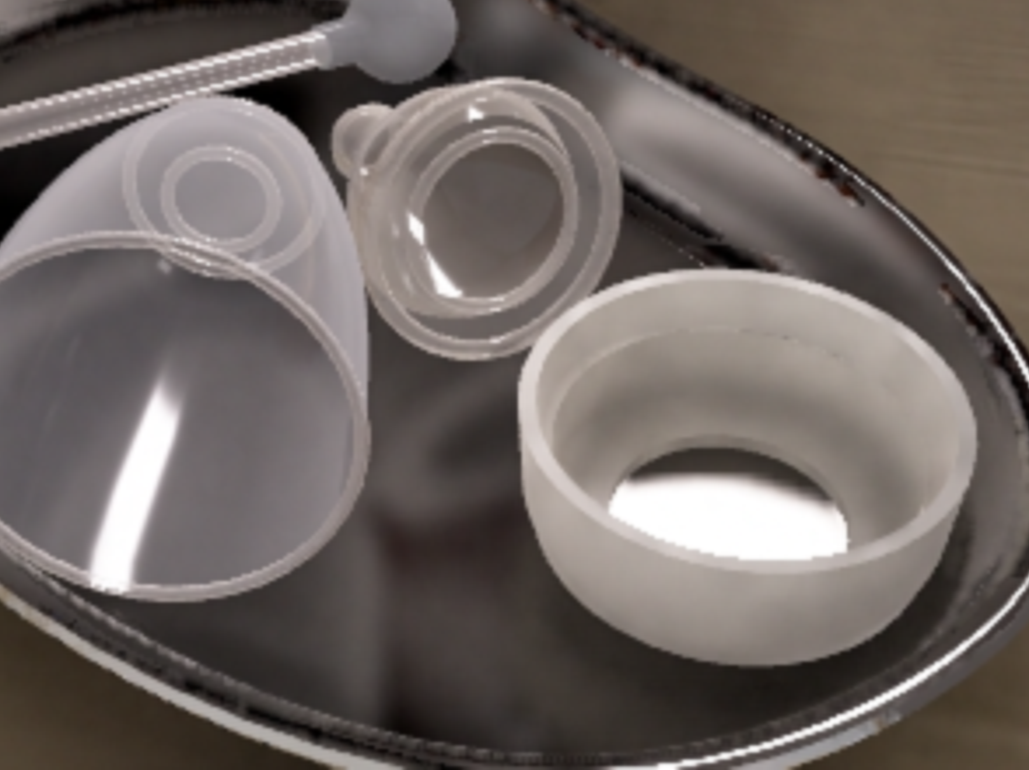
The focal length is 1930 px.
Question: What's the actual width across the white collar ring?
[A] 6.9 centimeters
[B] 9.7 centimeters
[C] 3.5 centimeters
[D] 4.9 centimeters
Answer: [D] 4.9 centimeters

